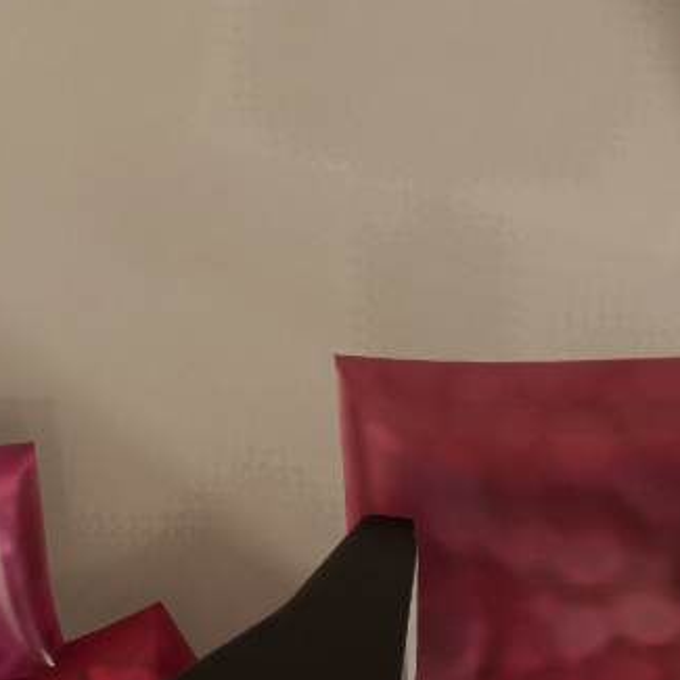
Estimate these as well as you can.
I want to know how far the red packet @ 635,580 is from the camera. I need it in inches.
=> 4.1 inches
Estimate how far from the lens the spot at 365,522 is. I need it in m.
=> 0.104 metres
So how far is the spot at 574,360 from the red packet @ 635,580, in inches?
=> 0.7 inches
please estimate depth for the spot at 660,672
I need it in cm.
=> 11.0 centimetres
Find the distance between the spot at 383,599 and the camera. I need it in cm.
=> 8.1 centimetres
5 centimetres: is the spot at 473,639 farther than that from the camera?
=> yes
